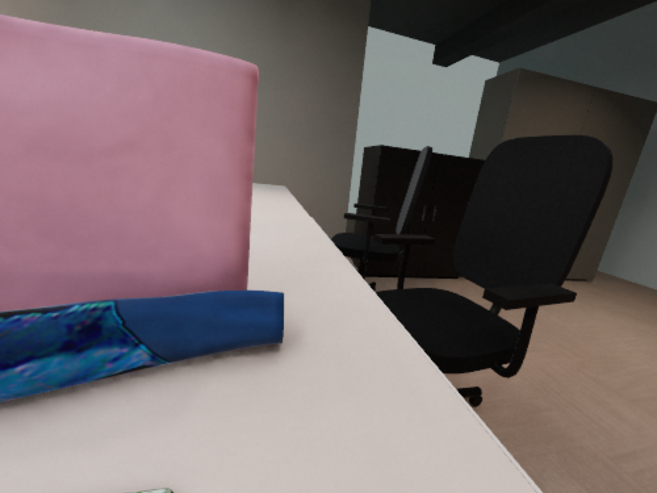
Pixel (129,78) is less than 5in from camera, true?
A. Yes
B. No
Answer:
B
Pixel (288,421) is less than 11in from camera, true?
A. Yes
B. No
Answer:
A
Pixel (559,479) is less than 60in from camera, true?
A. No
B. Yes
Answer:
B
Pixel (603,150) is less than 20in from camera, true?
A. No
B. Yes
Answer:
A
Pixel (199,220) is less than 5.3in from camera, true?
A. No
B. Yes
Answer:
A
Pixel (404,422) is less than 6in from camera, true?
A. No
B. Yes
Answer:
A
